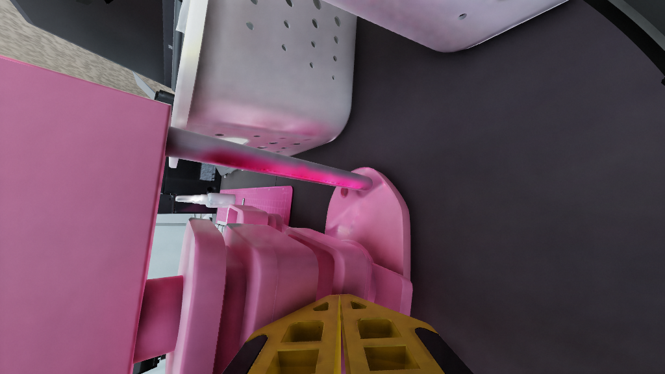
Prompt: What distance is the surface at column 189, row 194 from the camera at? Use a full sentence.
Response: The range from the camera to the surface at column 189, row 194 is 0.566 m.

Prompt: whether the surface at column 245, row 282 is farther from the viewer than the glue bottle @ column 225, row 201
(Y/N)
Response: N.

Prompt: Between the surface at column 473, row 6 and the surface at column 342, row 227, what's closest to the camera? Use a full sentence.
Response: When the surface at column 473, row 6 and the surface at column 342, row 227 are compared by distance to the camera, the closer is the surface at column 473, row 6.

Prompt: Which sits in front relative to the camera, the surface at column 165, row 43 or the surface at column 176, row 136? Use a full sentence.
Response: Between the surface at column 165, row 43 and the surface at column 176, row 136, the one closer to the camera is the surface at column 176, row 136.

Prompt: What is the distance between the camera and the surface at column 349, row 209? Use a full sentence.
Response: The surface at column 349, row 209 is at a depth of 0.150 m.

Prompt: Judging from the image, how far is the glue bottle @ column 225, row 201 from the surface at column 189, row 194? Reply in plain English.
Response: Straight-line distance, the glue bottle @ column 225, row 201 to the surface at column 189, row 194: 0.212 m.

